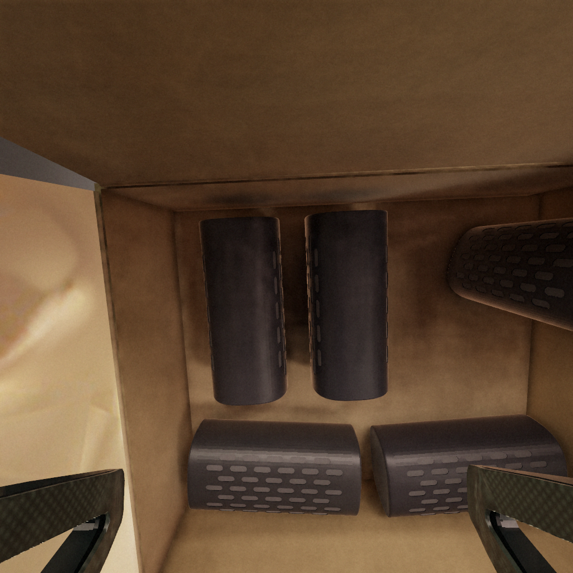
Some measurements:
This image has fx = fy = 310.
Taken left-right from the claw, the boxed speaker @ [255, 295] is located 3.6cm to the left.
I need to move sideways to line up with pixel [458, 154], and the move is 11.8cm to the right.
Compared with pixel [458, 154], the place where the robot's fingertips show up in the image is lower.
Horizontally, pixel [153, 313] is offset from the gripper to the left.
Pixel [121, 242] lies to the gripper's left.
